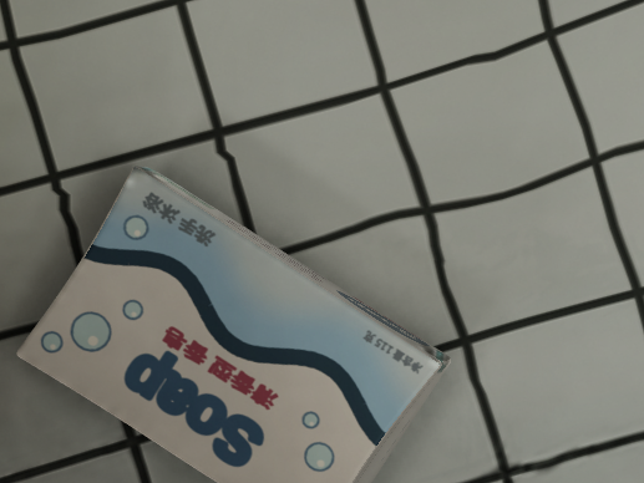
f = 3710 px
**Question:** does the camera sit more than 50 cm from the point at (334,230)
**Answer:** yes

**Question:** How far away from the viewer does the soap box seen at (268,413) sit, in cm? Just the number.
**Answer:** 98.5

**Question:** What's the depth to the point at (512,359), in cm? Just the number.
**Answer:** 101.0

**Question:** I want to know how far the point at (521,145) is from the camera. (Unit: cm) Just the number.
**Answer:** 101.3

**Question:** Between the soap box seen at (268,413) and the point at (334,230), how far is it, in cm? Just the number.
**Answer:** 6.2

